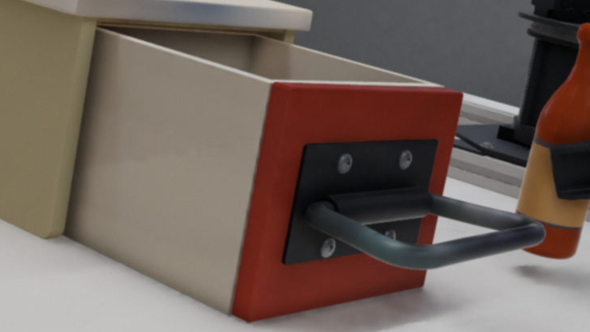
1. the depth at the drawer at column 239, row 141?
roughly 0.435 meters
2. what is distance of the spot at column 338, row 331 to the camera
roughly 0.449 meters
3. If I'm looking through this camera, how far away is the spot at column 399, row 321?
roughly 0.474 meters
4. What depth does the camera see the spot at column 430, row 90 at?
roughly 0.490 meters
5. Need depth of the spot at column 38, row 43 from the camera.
roughly 0.486 meters
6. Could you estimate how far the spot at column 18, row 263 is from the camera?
roughly 0.458 meters
